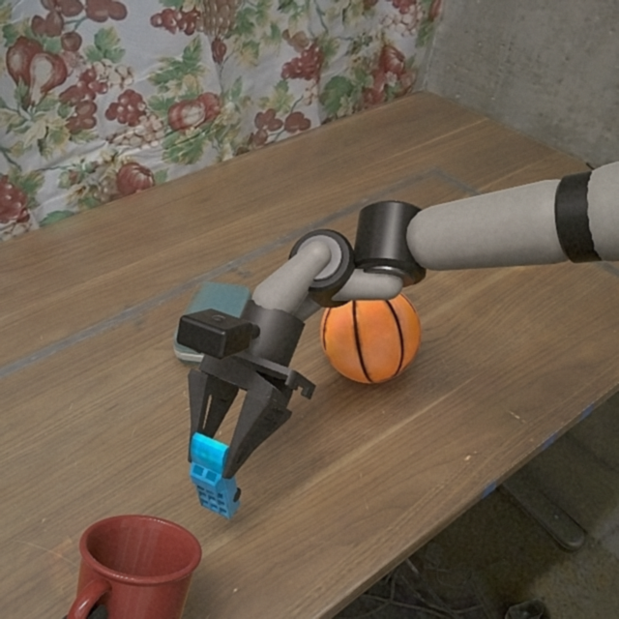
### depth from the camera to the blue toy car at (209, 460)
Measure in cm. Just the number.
52.3

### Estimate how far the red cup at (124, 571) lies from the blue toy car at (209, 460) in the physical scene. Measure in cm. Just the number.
12.1

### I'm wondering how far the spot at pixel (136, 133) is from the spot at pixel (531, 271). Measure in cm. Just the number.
65.5

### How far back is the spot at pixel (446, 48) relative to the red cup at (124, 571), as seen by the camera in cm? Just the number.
76.4

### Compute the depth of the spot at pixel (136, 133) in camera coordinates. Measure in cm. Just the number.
103.8

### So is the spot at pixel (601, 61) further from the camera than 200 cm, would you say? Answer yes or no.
No.

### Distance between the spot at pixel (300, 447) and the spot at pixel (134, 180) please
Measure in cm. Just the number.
60.7

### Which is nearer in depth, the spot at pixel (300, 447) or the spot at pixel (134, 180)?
spot at pixel (300, 447)

